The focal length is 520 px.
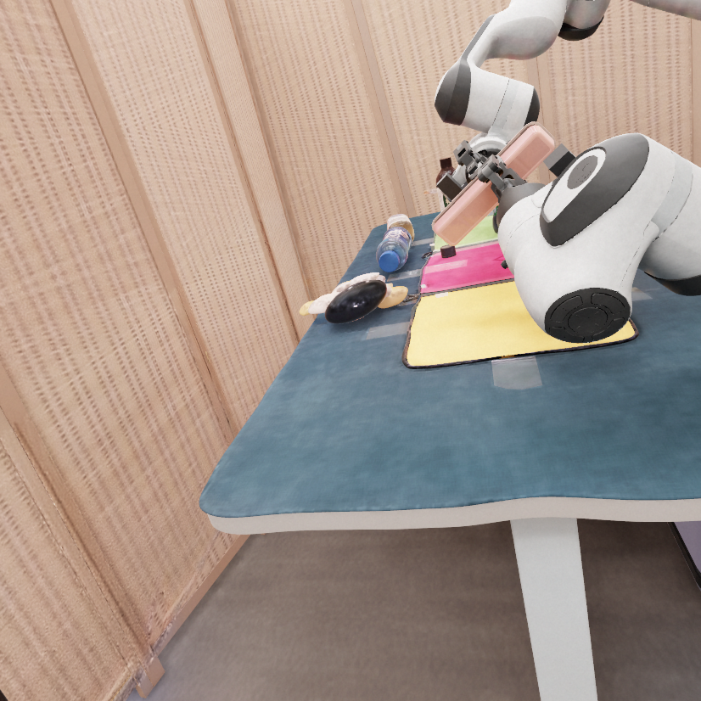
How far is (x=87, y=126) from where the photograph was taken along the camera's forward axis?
1094 mm

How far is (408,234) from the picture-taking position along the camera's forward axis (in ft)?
4.094

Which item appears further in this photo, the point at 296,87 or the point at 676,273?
the point at 296,87

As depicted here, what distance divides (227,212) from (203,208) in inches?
4.61

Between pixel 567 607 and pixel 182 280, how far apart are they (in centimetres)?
108.4

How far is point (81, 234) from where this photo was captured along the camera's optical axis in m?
1.075

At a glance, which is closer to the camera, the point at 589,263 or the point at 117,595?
the point at 589,263

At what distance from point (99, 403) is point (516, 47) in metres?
1.109

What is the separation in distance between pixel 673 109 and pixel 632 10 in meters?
0.342

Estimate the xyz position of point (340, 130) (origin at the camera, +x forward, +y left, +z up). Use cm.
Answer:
(197.7, 3.9, 85.0)

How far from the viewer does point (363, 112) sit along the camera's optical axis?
192.8 cm

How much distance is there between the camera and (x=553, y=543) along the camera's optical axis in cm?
68.7

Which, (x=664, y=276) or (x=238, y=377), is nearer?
(x=664, y=276)

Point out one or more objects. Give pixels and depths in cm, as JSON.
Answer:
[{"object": "pink cloth", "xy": [457, 275], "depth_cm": 101.3}, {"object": "pink case", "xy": [467, 217], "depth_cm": 75.0}, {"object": "yellow cloth", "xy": [457, 340], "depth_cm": 73.6}, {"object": "blue water bottle", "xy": [400, 237], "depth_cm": 118.8}]

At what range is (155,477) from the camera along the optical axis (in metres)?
1.234

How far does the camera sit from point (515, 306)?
0.797 metres

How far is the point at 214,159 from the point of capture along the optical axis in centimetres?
149.7

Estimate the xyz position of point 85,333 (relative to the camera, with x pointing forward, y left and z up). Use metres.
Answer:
(1.079, 0.557, 0.037)
